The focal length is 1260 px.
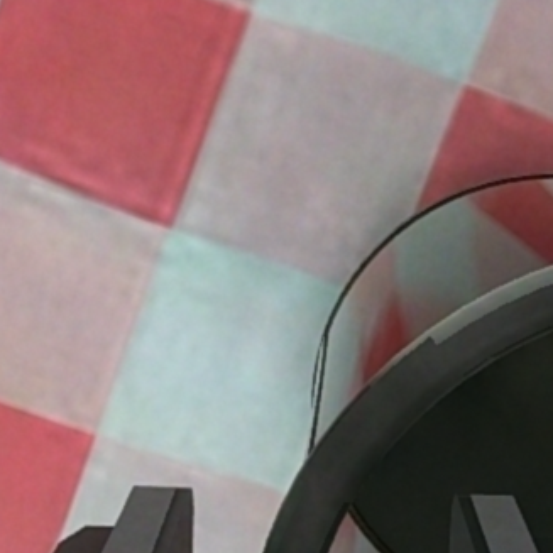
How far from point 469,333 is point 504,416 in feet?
0.34

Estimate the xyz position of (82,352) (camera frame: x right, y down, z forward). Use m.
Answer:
(-0.035, 0.014, 0.230)

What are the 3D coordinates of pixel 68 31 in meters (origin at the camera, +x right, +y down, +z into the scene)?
(-0.036, -0.042, 0.218)

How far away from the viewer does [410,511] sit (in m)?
0.23

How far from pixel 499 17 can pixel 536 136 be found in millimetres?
22

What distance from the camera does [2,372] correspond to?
23.2 cm

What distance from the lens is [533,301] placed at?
0.407ft

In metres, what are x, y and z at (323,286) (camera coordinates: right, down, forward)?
(0.008, 0.002, 0.225)

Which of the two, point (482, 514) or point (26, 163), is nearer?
point (482, 514)

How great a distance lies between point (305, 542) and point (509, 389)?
0.10 meters

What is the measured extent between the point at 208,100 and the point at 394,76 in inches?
1.29

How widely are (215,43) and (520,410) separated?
0.09 m

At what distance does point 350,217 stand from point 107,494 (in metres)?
0.07

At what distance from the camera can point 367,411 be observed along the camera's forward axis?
0.419ft

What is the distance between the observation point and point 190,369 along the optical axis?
22.9 centimetres

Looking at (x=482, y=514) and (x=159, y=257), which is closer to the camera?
(x=482, y=514)

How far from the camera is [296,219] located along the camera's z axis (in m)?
0.22

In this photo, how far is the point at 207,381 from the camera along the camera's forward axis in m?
0.23

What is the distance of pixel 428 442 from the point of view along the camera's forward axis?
8.95 inches

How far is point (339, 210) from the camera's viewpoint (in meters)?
0.22
